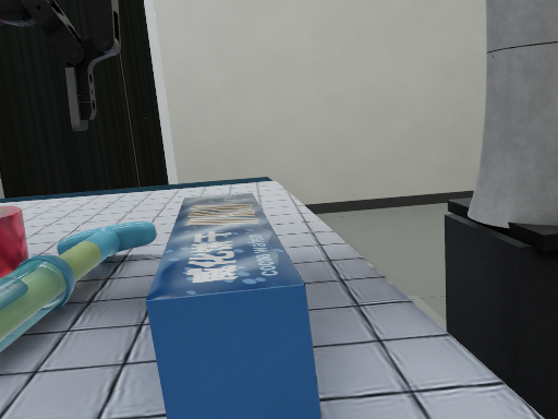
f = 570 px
Query: Would you say the spot at 544,316 or the blue box near 220,361 is farther from the camera? Reply in plain English.
Result: The spot at 544,316 is further away.
Query: what is distance of the spot at 474,253 to the camera
Reply in plain English.
Result: That's 49.5 centimeters.
Query: Order the spot at 276,363 and the spot at 517,82 by distance to the camera: which is closest? Reply in plain English.
Result: The spot at 276,363 sits closer.
Query: What distance separates the spot at 94,2 from the camera? Reply in plain English.
Result: The spot at 94,2 sits about 33.3 centimeters away.
Query: Which is at a greater distance from the camera, the spot at 513,115 or the spot at 245,249? Reply in plain English.
Result: The spot at 513,115 is the farther one.
Query: Say how far the blue box near 220,361 is from the spot at 245,249. Reply in plain English.
Result: Just about 5.3 centimeters.
